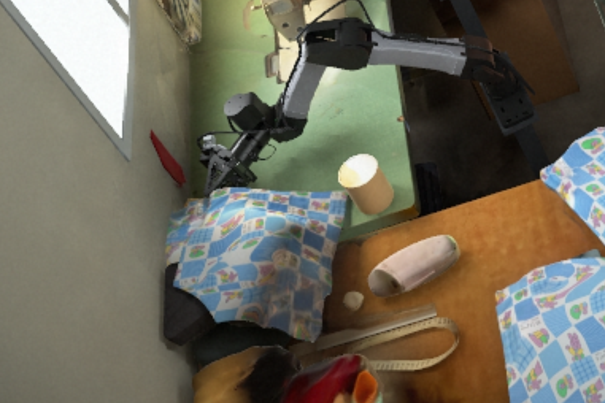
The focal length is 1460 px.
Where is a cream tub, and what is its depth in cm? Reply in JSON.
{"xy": [366, 191], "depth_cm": 289.0}
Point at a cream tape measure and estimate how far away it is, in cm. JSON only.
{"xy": [408, 364], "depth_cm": 270.2}
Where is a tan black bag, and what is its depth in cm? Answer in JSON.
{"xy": [258, 387], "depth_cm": 267.7}
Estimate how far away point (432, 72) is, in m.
4.20
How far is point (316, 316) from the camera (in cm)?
277.1
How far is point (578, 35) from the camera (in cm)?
406.7
